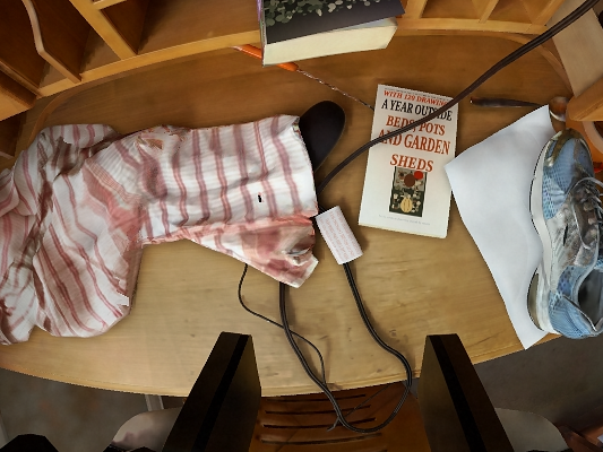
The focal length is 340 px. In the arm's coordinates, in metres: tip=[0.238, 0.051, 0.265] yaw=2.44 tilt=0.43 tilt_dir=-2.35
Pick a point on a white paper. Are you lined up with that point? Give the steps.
White paper: at (500, 164)
Spot straight below the gripper: (331, 284)
Offset right in the image ~ 0.219 m
Offset up in the image ~ 0.146 m
Image right, in the arm's axes = (cos(yaw), sin(yaw)) = (cos(2.44), sin(2.44)) = (-0.764, 0.645)
Image up, in the arm's axes = (-sin(yaw), cos(yaw)) = (-0.645, -0.764)
Move = offset right * image right + offset up * image up = 0.219 * (-0.764, 0.645) + 0.146 * (-0.645, -0.764) = (-0.261, 0.030) m
New position = tip + move = (0.238, 0.051) + (-0.261, 0.030) = (-0.023, 0.081) m
Length of the move = sqrt((-0.261)**2 + 0.030**2) = 0.263 m
Lined up (within 0.02 m)? 0.263 >= 0.02, so no
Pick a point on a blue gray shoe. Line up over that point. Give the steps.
Blue gray shoe: at (567, 276)
Spot straight below the gripper: (331, 284)
Offset right in the image ~ 0.263 m
Offset up in the image ~ -0.002 m
Image right, in the arm's axes = (cos(yaw), sin(yaw)) = (cos(2.44), sin(2.44)) = (-0.764, 0.645)
Image up, in the arm's axes = (-sin(yaw), cos(yaw)) = (-0.645, -0.764)
Move = offset right * image right + offset up * image up = 0.263 * (-0.764, 0.645) + (-0.002) * (-0.645, -0.764) = (-0.200, 0.171) m
New position = tip + move = (0.238, 0.051) + (-0.200, 0.171) = (0.038, 0.222) m
Length of the move = sqrt((-0.200)**2 + 0.171**2) = 0.263 m
Lined up already (within 0.02 m)? 0.263 >= 0.02, so no
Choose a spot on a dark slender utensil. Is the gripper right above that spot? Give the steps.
Dark slender utensil: at (475, 101)
Spot straight below the gripper: (331, 284)
Offset right in the image ~ 0.194 m
Offset up in the image ~ 0.234 m
Image right, in the arm's axes = (cos(yaw), sin(yaw)) = (cos(2.44), sin(2.44)) = (-0.764, 0.645)
Image up, in the arm's axes = (-sin(yaw), cos(yaw)) = (-0.645, -0.764)
Move = offset right * image right + offset up * image up = 0.194 * (-0.764, 0.645) + 0.234 * (-0.645, -0.764) = (-0.299, -0.054) m
New position = tip + move = (0.238, 0.051) + (-0.299, -0.054) = (-0.061, -0.003) m
Length of the move = sqrt((-0.299)**2 + (-0.054)**2) = 0.304 m
Lined up (within 0.02 m)? 0.304 >= 0.02, so no
